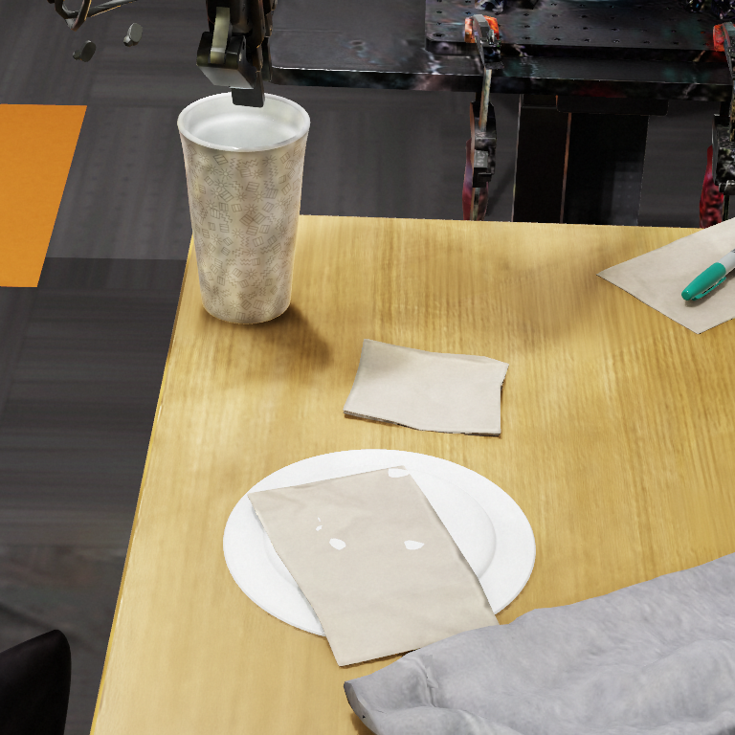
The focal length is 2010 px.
closer one? the spot at (311,2) / the brown napkin at (367,575)
The brown napkin at (367,575).

Range to the white plate at (457,494)?
Approx. 1.25 meters.

Camera distance of the spot at (210,716)?
Approx. 1.10 meters.

I'm wondering how far the brown napkin at (367,575) is from the mottled cup at (231,205).
Approx. 0.31 meters.

I'd like to know which is nearer the camera: the spot at (479,363) or the spot at (553,51).
The spot at (479,363).

Depth check: which is nearer the camera, the mottled cup at (231,205) or the spot at (19,631)?
The mottled cup at (231,205).

From this vantage point, how far off is the spot at (427,446)?
Approx. 1.31 meters.

